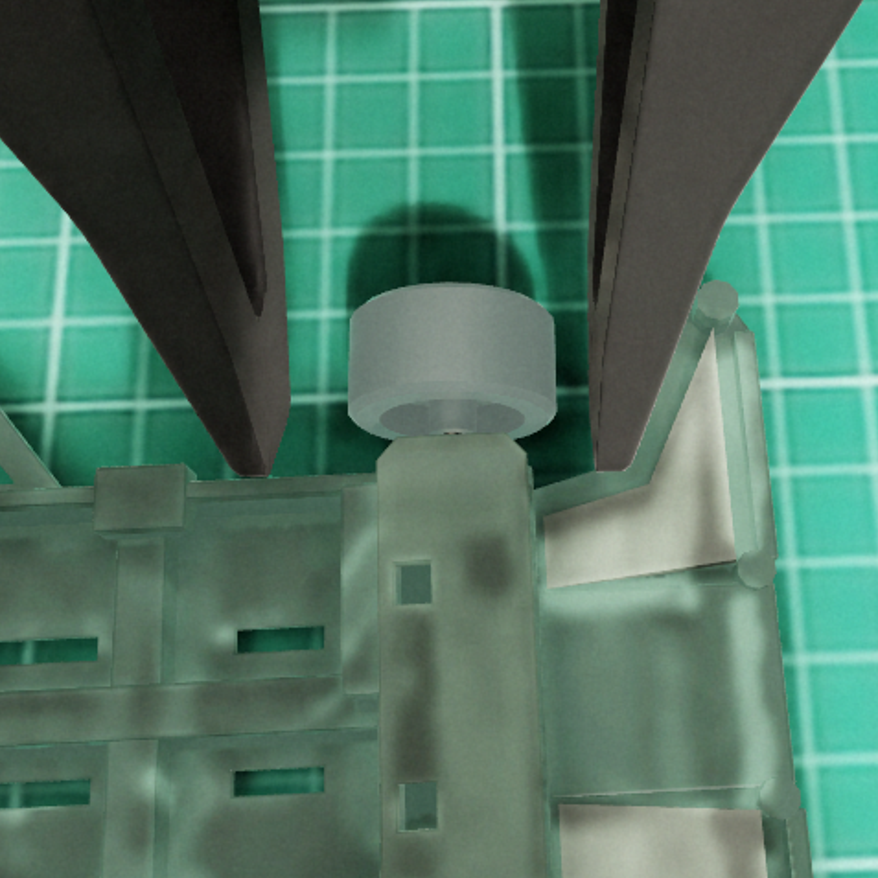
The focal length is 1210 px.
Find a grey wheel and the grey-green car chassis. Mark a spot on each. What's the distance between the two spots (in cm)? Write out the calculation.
Grey wheel: pixel (470, 385), depth: about 11.3 cm
Grey-green car chassis: pixel (531, 739), depth: about 10.8 cm
Offset across the image: about 3.2 cm
Depth offset = 11.3 - 10.8 = 0.5 cm
Distance = sqrt(offset across the image^2 + depth offset^2) = sqrt(3.2^2 + 0.5^2) = 3.2 cm
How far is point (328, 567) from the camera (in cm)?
12.5
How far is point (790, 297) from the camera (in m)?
0.138
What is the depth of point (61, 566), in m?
0.125
